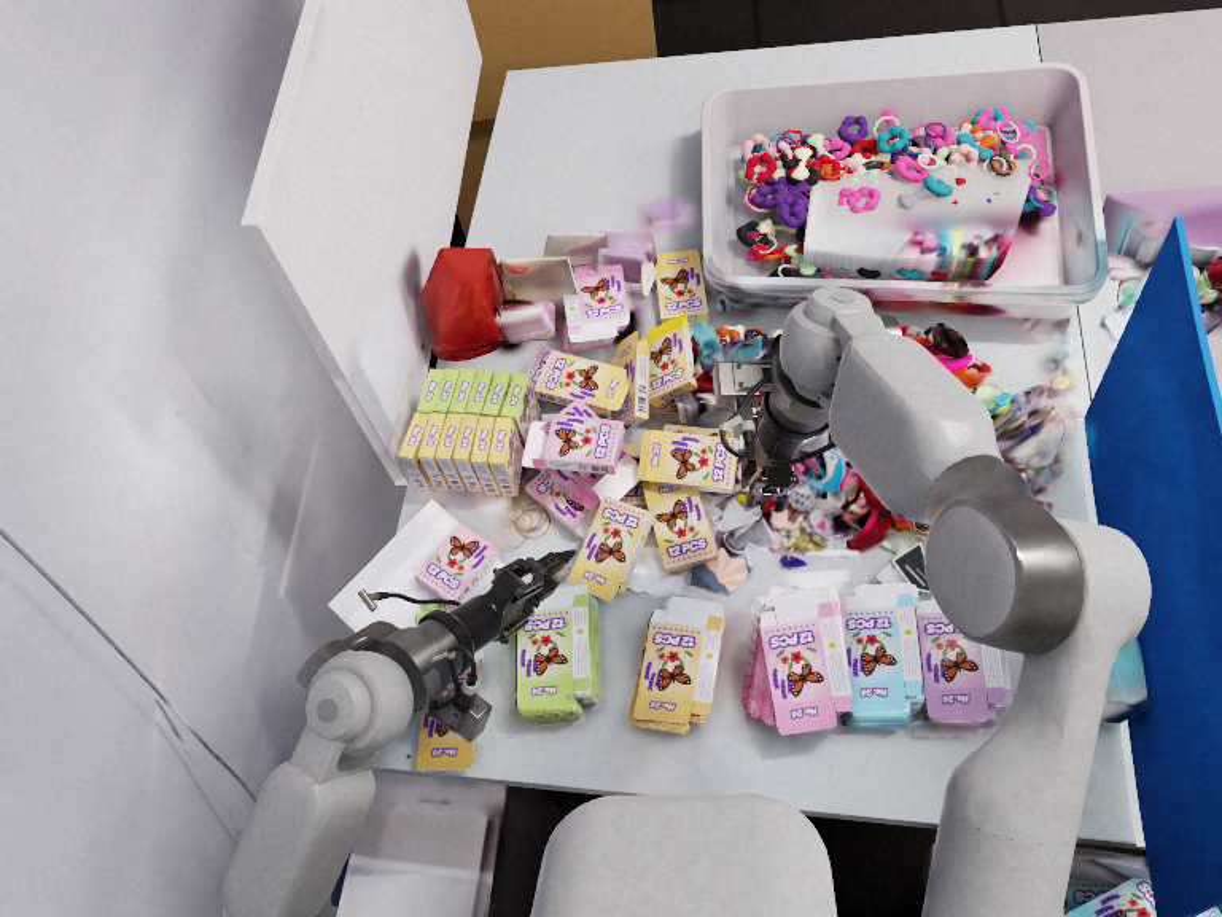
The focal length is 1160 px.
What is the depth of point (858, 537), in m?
1.415
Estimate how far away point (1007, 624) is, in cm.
72.3
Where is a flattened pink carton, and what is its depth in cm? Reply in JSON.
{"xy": [799, 696], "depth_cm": 127.4}
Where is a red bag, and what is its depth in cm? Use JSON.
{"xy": [467, 322], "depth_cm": 154.3}
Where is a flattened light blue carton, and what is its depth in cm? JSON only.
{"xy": [867, 650], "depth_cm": 130.0}
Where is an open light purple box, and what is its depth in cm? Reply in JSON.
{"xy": [594, 456], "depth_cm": 141.1}
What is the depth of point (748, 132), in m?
1.737
